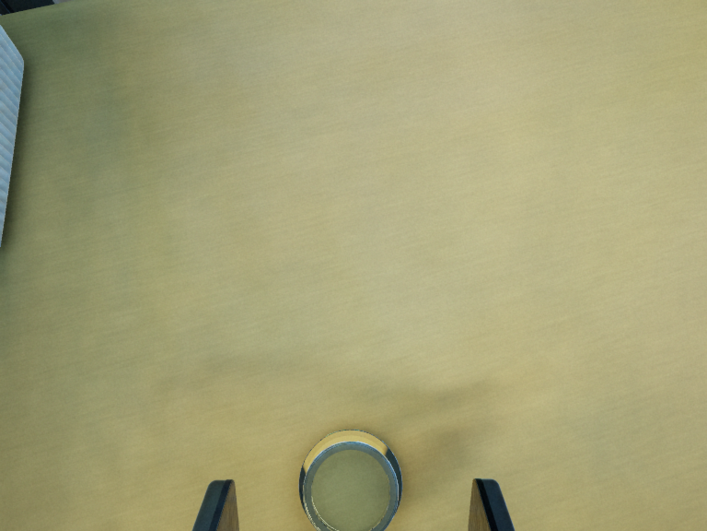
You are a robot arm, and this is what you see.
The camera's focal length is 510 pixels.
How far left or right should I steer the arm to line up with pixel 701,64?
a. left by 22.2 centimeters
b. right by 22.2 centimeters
b. right by 22.2 centimeters
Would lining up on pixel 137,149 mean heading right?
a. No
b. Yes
a. No
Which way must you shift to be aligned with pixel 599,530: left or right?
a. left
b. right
b. right
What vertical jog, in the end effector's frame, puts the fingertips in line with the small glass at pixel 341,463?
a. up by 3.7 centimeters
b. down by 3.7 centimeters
b. down by 3.7 centimeters
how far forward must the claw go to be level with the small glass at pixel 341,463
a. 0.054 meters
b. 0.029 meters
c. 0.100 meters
a. 0.054 meters
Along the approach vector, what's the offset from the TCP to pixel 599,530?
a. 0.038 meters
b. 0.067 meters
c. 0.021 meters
b. 0.067 meters
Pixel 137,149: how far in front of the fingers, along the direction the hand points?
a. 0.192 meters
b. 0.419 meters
a. 0.192 meters
